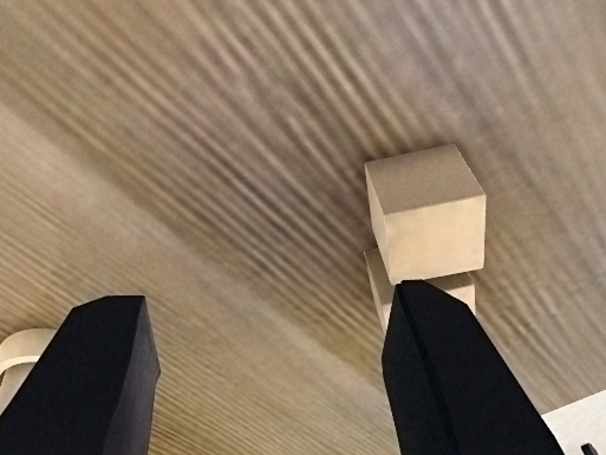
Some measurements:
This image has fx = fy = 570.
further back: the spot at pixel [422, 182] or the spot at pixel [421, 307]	the spot at pixel [422, 182]
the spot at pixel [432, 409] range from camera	9.4 cm
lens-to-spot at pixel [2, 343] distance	22.2 cm
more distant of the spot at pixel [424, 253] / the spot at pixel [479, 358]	the spot at pixel [424, 253]
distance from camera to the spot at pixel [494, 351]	10.2 cm
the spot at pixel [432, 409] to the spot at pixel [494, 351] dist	1.6 cm
